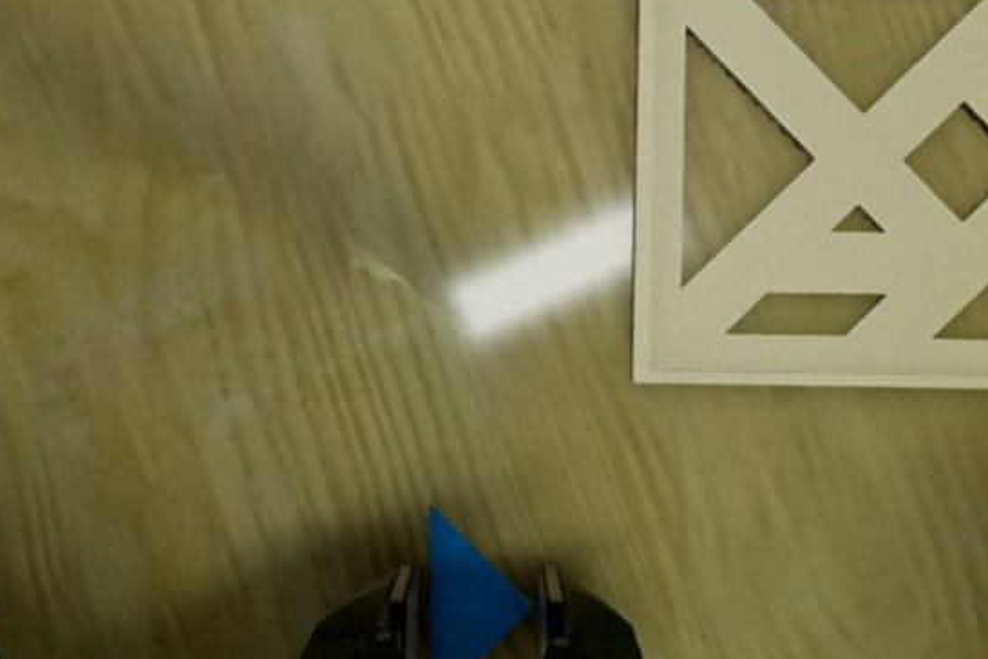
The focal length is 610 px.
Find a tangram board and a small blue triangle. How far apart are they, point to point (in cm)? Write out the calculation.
Tangram board: at (967, 60), depth ≈ 17.7 cm
Small blue triangle: at (478, 612), depth ≈ 17.9 cm
Offset across the image ≈ 21.4 cm
Depth offset = 17.9 - 17.7 = 0.2 cm
Straight-line distance = √(offset across the image² + depth offset²) = √(21.4² + 0.2²) = 21.4 cm
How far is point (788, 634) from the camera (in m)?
0.181
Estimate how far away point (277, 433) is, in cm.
18.1
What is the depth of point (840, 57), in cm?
17.9
